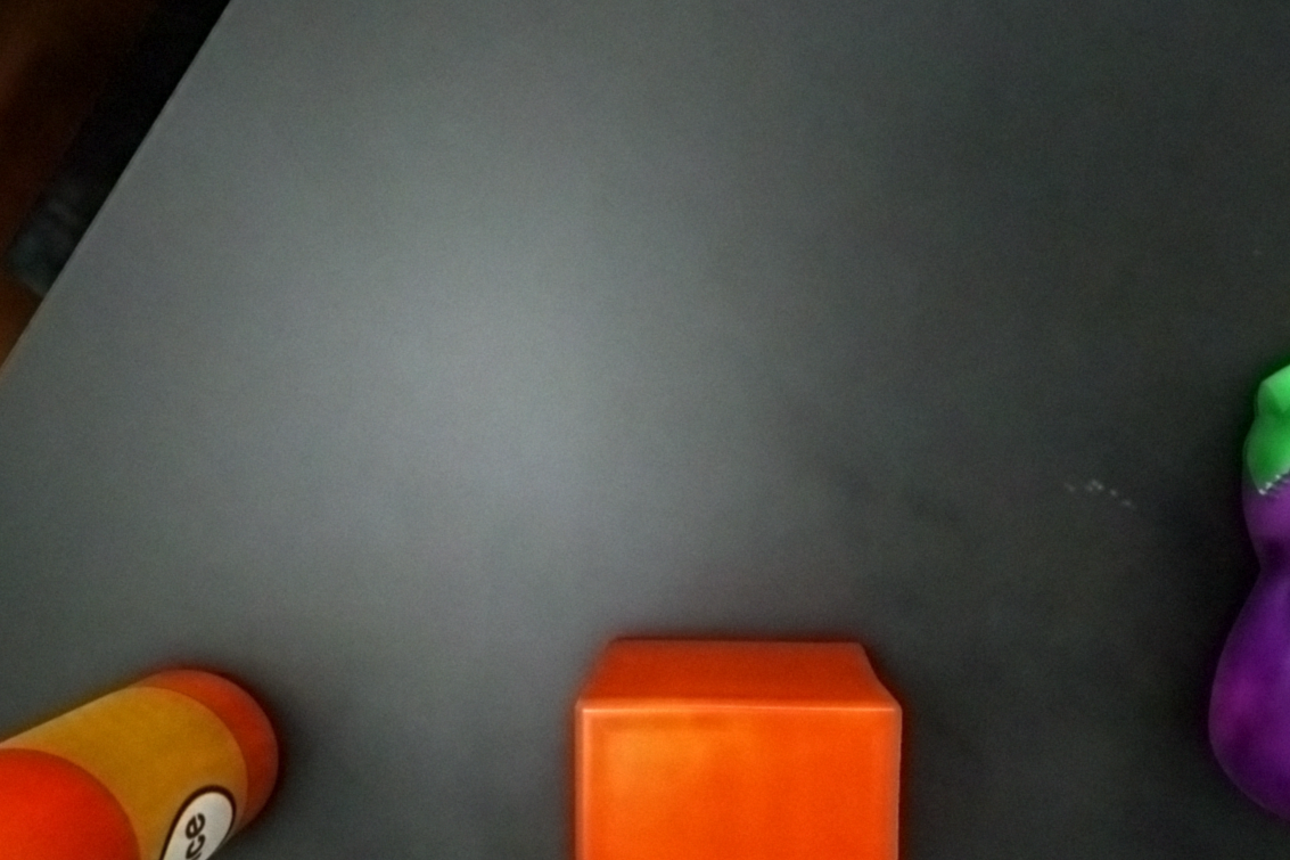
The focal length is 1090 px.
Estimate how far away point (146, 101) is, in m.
0.870
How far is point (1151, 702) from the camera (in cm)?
20.1
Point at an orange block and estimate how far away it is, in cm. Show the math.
Location: (775, 750)
Edge pixels: (574, 822), (898, 822)
Apparent size = 898 - 574 = 324 px
True size ≈ 4.6 cm
Distance = focal length × true size / apparent size = 1090 × 4.6 / 324 = 15.5 cm
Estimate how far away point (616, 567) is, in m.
0.197
